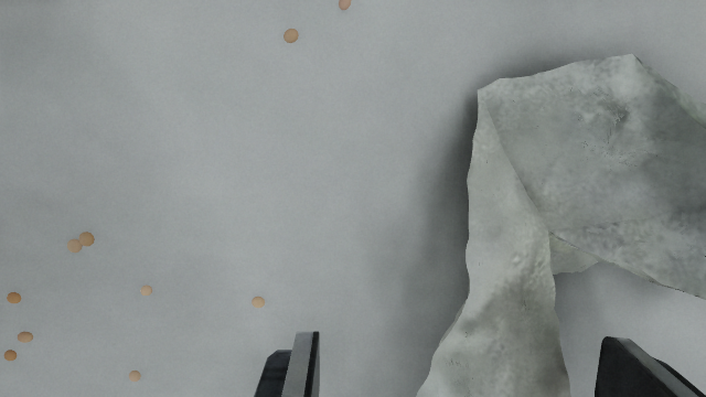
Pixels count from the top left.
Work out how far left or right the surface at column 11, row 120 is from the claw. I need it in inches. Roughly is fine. left 5in
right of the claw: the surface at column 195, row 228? no
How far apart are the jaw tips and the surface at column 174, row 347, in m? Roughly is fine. 0.09m
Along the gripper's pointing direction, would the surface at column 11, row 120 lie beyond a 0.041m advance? no
